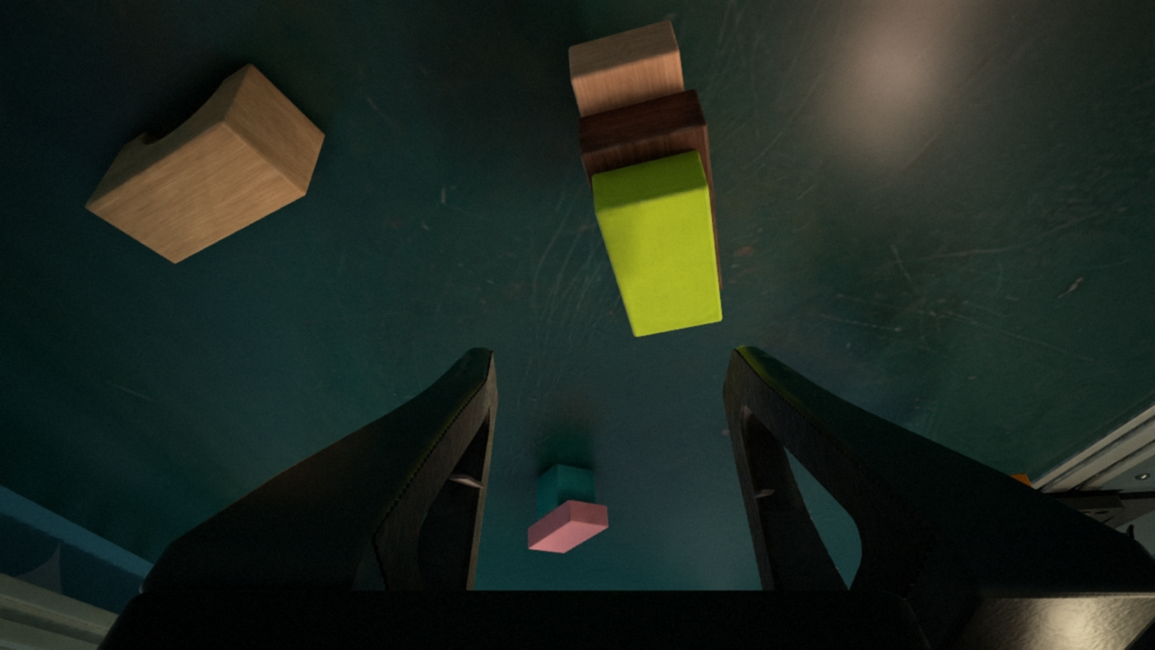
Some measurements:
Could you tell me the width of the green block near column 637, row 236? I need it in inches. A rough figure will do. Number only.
1
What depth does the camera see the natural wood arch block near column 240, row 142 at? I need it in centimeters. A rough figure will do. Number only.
16
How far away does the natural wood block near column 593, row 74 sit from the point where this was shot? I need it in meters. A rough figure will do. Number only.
0.13
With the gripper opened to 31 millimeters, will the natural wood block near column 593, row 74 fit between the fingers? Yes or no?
yes
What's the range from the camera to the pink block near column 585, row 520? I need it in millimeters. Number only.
374
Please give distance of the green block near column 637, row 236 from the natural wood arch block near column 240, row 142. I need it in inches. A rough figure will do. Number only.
4
